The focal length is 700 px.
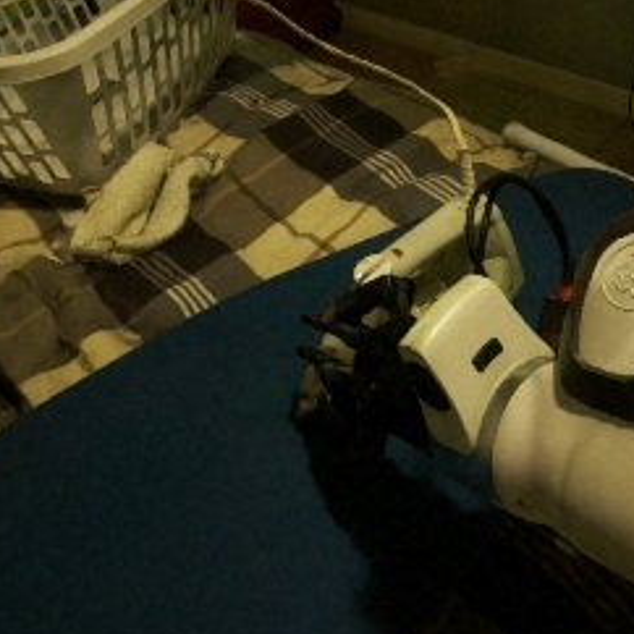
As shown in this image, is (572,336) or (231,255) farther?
(231,255)

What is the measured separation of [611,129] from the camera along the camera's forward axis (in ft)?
6.66

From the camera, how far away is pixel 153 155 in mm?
832

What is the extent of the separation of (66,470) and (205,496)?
126 mm

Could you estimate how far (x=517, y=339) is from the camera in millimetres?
393

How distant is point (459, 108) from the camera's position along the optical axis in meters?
2.14

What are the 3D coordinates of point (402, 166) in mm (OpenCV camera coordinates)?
(108, -197, 889)

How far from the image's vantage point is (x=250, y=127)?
97.0 centimetres

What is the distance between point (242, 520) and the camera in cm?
56.9

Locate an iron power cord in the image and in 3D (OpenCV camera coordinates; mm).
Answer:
[467, 189], at (130, -114, 612)

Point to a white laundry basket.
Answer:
(56, 119)

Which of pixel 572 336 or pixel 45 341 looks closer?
pixel 572 336

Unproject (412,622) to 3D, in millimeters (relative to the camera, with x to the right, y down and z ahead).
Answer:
(64, 207, 521)

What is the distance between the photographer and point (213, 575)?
0.54 metres

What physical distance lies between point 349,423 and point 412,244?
0.16 metres

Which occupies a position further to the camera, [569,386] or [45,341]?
[45,341]

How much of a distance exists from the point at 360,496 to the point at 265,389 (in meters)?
0.13

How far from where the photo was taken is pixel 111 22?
2.436 ft

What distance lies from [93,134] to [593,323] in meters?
0.69
